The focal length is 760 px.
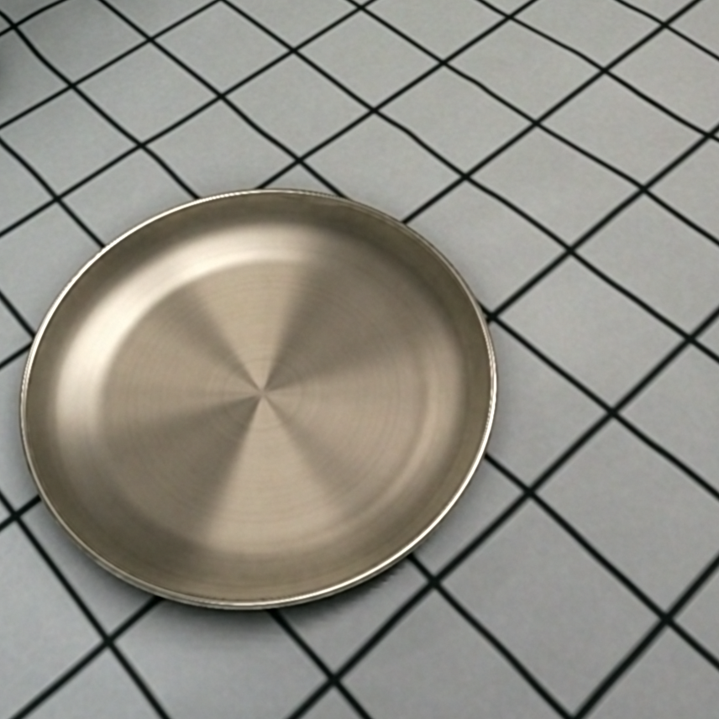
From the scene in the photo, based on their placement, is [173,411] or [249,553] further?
[173,411]

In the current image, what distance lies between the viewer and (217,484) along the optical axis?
0.214m

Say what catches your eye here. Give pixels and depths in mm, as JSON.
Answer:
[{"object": "silver metal plate", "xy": [155, 388], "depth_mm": 230}]

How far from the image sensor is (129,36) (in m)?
0.316

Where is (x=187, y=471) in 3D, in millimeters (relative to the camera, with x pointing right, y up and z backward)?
(-50, -32, -216)

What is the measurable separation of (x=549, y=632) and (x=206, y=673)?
0.292 ft

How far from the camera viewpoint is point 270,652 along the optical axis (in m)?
0.192

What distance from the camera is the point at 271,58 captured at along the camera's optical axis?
308mm

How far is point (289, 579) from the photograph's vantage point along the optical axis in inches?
7.61

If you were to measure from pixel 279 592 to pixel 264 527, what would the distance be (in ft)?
0.077

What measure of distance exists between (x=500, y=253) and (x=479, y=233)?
0.034 feet

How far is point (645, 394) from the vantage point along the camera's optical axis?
0.230m

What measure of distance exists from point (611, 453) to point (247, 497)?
10.5 cm

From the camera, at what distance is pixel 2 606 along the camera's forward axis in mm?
197

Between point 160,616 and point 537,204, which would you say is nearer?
point 160,616

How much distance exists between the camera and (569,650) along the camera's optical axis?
192 mm

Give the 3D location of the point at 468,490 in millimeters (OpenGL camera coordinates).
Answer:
(30, -37, -214)

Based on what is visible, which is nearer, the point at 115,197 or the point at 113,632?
the point at 113,632
